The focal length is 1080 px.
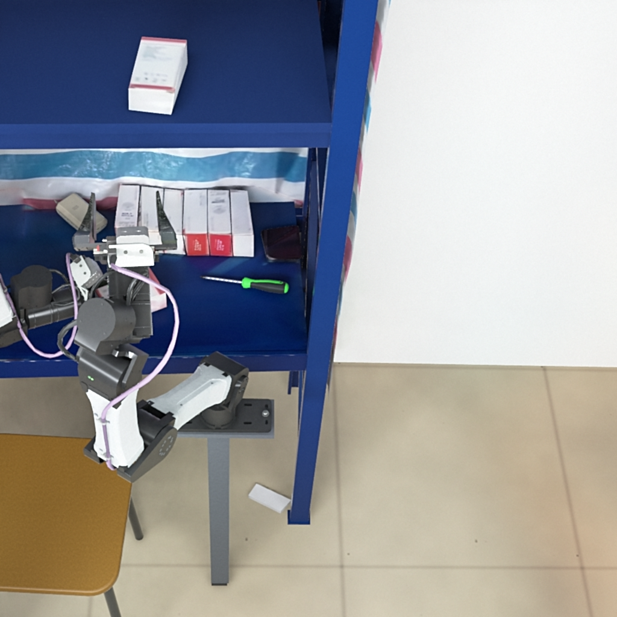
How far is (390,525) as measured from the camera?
2.72 metres

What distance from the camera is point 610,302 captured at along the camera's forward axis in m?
2.83

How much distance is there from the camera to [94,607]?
253.8 centimetres

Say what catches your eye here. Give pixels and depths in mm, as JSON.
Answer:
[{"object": "dark flat slab", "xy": [287, 241], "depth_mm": 2315}, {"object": "box", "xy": [194, 200], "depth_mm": 2291}]

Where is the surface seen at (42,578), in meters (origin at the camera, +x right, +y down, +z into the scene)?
(-0.522, 0.530, 2.112)

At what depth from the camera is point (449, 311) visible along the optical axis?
112.02 inches

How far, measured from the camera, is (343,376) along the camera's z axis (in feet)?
9.81

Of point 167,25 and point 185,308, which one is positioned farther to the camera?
point 185,308

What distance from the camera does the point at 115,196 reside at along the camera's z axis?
2.35 meters

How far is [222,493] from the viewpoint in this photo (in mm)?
2221

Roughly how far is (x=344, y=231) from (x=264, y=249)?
0.48 metres

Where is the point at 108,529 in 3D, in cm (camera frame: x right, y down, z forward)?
(-40.6, 44.9, 218.4)

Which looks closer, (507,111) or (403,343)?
(507,111)

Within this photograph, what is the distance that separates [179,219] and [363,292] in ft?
2.21

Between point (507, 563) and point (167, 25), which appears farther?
point (507, 563)

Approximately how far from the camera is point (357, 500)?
275.4cm

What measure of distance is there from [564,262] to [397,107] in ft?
2.25

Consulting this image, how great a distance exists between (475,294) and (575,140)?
1.846 feet
